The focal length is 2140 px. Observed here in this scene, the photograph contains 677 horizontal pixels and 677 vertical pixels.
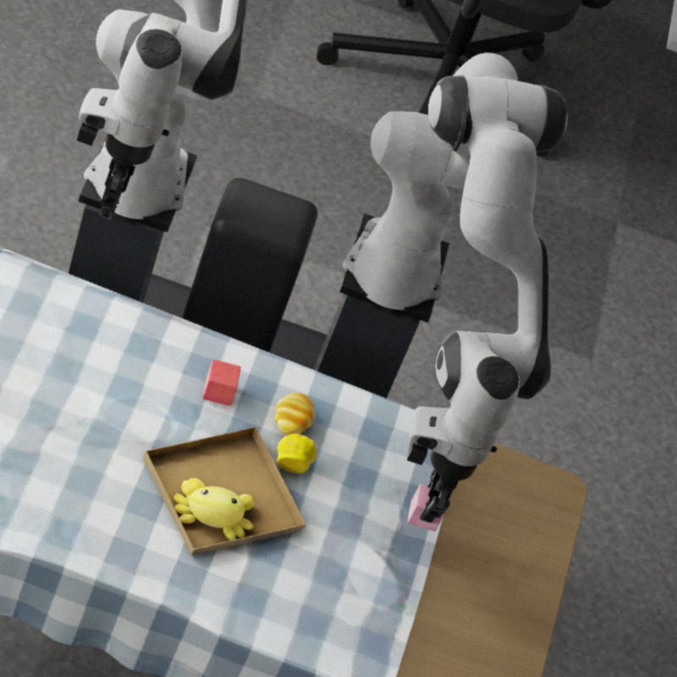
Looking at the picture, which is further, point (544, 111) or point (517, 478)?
point (517, 478)

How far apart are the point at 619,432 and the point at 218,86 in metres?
1.859

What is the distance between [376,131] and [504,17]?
1.475 m

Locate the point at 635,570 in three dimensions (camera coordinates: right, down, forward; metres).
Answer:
(0.639, 0.499, 4.599)

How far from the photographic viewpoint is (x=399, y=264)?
3808 mm

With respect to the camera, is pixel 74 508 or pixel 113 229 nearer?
pixel 74 508

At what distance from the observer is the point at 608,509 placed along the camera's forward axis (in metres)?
4.694

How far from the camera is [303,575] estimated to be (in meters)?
3.437

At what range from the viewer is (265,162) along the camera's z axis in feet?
16.858

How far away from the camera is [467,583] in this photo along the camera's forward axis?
351.5cm

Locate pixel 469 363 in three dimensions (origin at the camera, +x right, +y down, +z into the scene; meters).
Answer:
(0.201, 0.038, 3.288)

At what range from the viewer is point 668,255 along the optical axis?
5.299 metres

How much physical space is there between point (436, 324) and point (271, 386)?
4.250ft

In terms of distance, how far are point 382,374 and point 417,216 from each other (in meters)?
0.394

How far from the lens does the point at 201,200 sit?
4994mm

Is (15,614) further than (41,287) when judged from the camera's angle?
No

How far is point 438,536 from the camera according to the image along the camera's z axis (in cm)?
356.3
